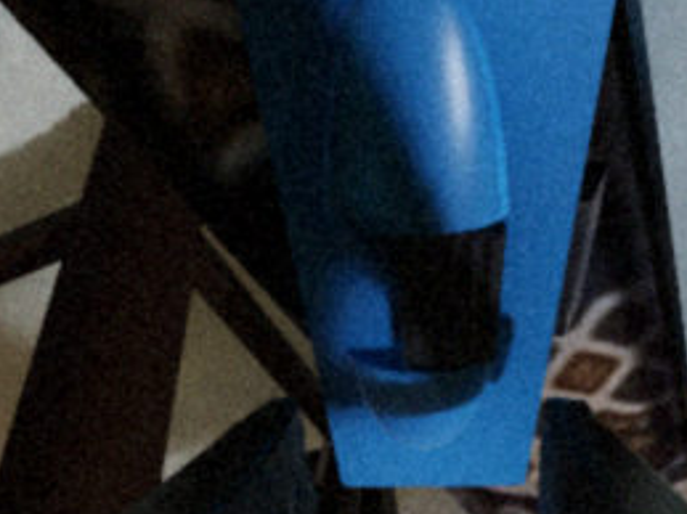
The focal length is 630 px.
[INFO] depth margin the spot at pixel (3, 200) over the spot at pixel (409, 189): 503 mm.
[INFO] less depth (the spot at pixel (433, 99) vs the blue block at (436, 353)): The spot at pixel (433, 99).
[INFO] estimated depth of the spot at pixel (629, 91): 82 mm.
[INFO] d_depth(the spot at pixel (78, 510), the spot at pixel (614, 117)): 209 mm.
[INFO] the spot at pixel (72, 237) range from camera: 409 mm.
